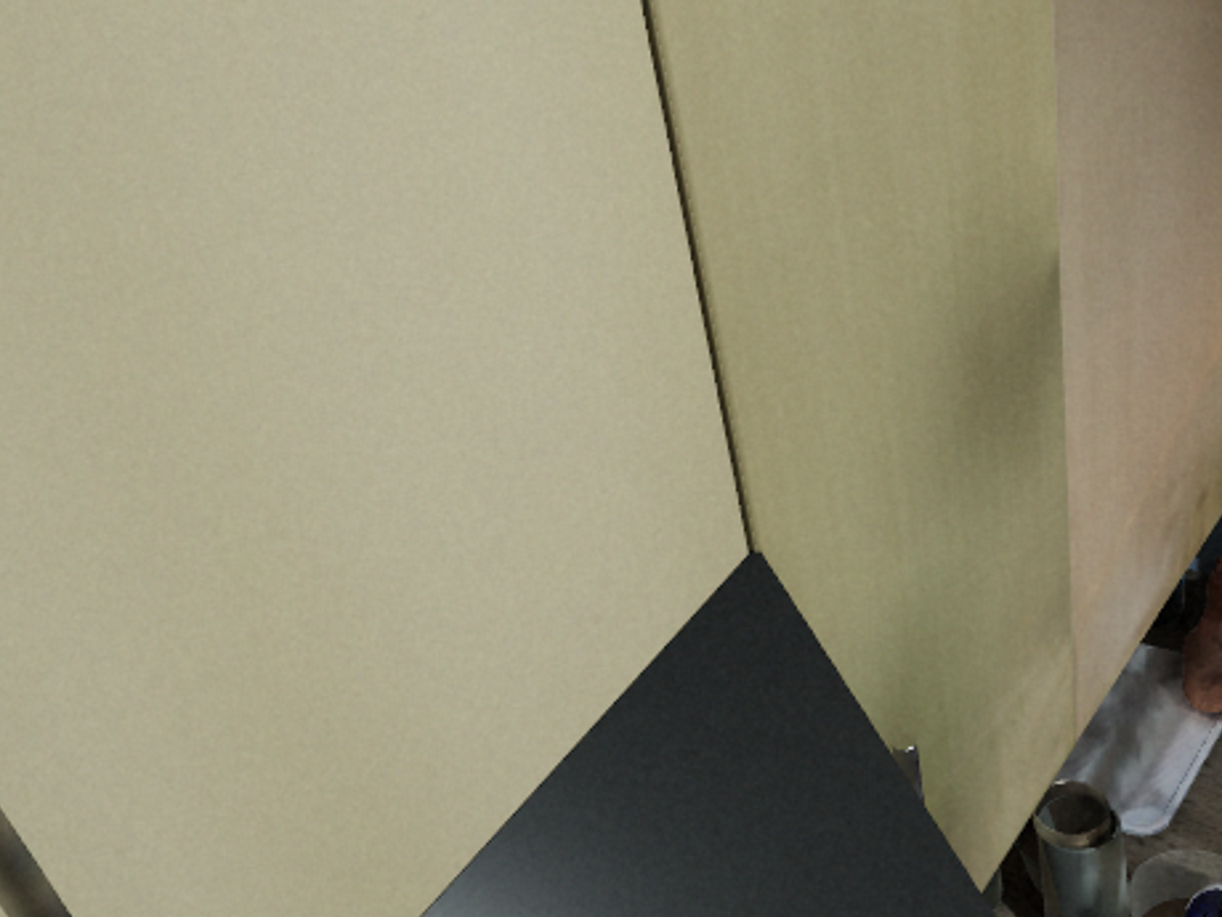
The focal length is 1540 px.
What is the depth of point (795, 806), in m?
0.593
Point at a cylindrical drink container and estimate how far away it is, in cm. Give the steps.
Pixel: (1085, 854)
Opposite edges: (1041, 885), (1125, 875)
Span in pixels = √((1125 − 1041)² + (885 − 875)²) = 85 px
Actual span ≈ 7.9 cm
Depth = focal length × actual span ÷ span in pixels = 1540 × 7.9 ÷ 85 = 143.1 cm
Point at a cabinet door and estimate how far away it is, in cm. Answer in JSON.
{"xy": [1167, 205], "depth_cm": 92.3}
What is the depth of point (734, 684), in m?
0.607
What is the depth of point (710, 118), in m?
0.539
